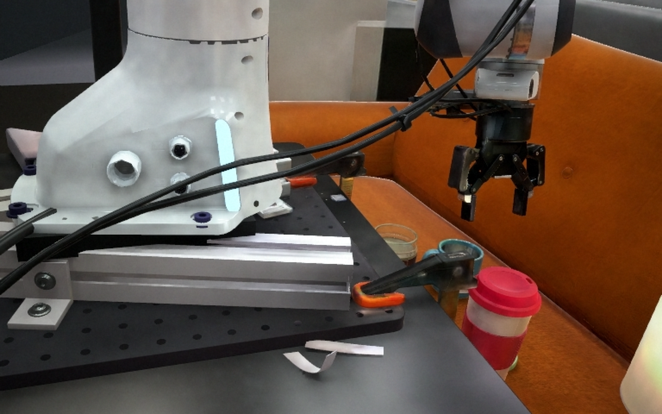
<question>what depth is the spot at pixel (177,277) at
I need it in cm. Leave out the unit.</question>
<answer>49.0</answer>
<question>what depth is the spot at pixel (84,370) at
I need it in cm. Leave out the unit.</question>
<answer>42.1</answer>
<question>what depth is the spot at pixel (633,369) at
I need it in cm. Leave out the unit.</question>
<answer>69.5</answer>
<question>what depth is the spot at pixel (407,336) at
I need it in cm. Leave out the unit.</question>
<answer>49.2</answer>
<question>what depth is the spot at pixel (641,203) at
I need it in cm. Leave out the unit.</question>
<answer>105.9</answer>
<question>what depth is the spot at pixel (121,70) at
I need it in cm. Leave out the unit.</question>
<answer>47.8</answer>
<question>Find the distance between the spot at pixel (297,230) and the camera. I need it in cm. Leave out the unit.</question>
<answer>62.0</answer>
